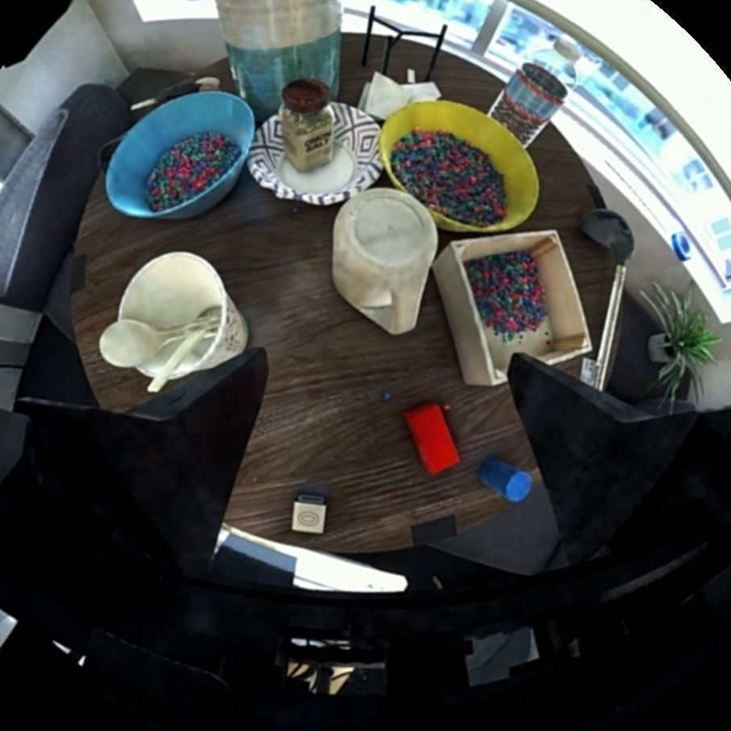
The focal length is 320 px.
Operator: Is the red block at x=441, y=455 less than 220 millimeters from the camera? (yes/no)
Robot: No.
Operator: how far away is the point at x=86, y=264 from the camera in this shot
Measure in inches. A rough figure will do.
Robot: About 11 inches.
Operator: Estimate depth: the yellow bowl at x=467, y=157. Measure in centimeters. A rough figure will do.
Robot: I'd say 32 centimeters.
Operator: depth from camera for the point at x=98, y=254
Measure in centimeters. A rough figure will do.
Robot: Roughly 29 centimeters.
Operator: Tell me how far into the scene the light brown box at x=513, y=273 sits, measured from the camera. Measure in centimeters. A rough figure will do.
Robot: That's 32 centimeters.
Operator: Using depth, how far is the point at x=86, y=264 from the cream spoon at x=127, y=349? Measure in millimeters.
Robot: 250 millimeters or so.
